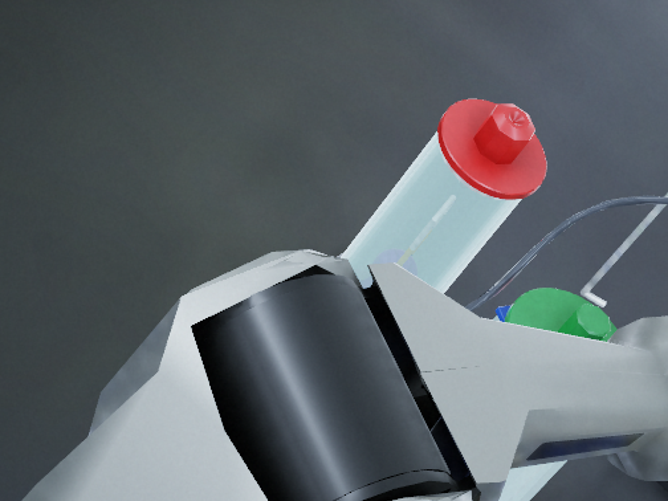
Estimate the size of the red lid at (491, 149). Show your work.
Actual size ≈ 4.3 cm
Edge pixels: (486, 193), (498, 104)
Size in the image = √((498 − 486)² + (193 − 104)²) = 90 px
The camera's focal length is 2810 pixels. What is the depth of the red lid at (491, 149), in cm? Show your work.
Distance = focal length × actual size ÷ size in the image = 2810 × 4.3 ÷ 90 = 134.3 cm
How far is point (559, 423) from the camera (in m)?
0.884
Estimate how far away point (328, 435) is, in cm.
81.9
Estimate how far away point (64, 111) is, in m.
1.444
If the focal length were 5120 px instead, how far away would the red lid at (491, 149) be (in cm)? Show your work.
Distance = focal length × actual size ÷ size in the image = 5120 × 4.3 ÷ 90 = 244.6 cm
